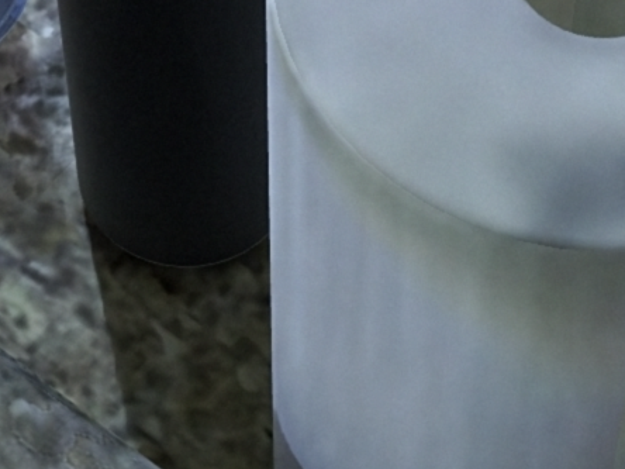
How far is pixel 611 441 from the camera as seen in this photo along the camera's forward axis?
94.1cm

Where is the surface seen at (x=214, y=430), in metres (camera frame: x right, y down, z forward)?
(-0.028, 0.057, 1.149)

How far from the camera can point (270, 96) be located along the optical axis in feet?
3.027

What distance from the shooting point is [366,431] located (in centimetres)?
98.5

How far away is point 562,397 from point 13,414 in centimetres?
17.1

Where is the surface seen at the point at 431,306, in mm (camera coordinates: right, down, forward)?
(27, 16, 899)

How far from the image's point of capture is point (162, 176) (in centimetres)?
111.8

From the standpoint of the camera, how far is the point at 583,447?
3.096 feet

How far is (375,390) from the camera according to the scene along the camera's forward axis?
960mm

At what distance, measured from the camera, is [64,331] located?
1163 mm

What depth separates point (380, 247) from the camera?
89.1 centimetres

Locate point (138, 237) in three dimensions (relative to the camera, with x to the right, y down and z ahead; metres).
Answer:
(-0.051, 0.001, 1.157)

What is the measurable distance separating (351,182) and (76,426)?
173mm

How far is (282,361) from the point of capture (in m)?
1.029

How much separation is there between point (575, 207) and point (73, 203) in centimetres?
34.8
